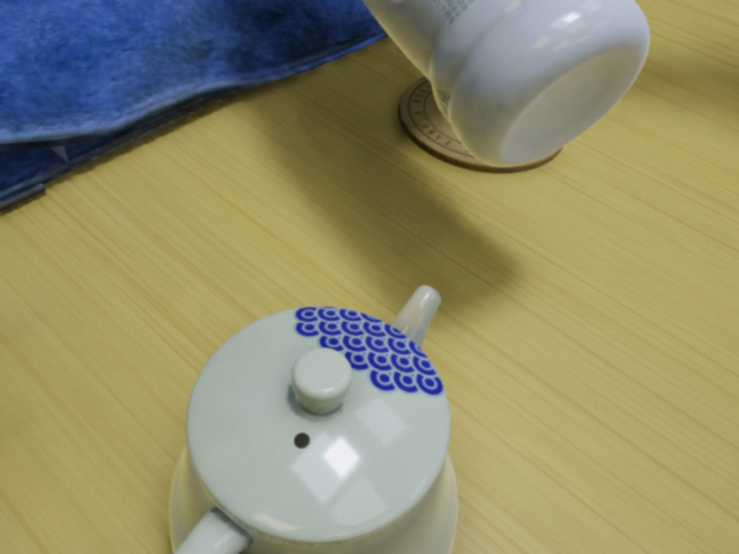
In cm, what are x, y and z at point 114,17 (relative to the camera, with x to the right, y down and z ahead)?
(-14.4, -14.7, 35.4)

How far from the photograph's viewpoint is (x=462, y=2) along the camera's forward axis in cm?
18.7

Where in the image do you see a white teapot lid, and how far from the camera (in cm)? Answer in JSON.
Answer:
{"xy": [316, 394], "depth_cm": 13.5}

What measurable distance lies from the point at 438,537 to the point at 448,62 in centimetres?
13.6

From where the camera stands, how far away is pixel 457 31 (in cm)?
18.6

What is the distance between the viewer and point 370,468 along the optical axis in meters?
0.137

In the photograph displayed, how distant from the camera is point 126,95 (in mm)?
318

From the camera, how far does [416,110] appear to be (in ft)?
1.163

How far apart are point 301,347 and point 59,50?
26.1 centimetres

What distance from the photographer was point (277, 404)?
144 mm

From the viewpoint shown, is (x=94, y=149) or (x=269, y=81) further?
(x=269, y=81)

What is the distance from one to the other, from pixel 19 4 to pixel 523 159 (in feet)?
0.969

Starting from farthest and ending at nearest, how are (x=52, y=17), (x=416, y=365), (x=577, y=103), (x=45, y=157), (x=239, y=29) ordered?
(x=239, y=29) → (x=52, y=17) → (x=45, y=157) → (x=577, y=103) → (x=416, y=365)

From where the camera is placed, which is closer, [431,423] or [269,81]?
[431,423]

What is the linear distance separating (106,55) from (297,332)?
0.249m

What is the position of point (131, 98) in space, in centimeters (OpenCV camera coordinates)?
(-12.1, -9.0, 31.7)

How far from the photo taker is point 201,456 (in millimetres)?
139

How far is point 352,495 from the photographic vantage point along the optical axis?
0.134 m
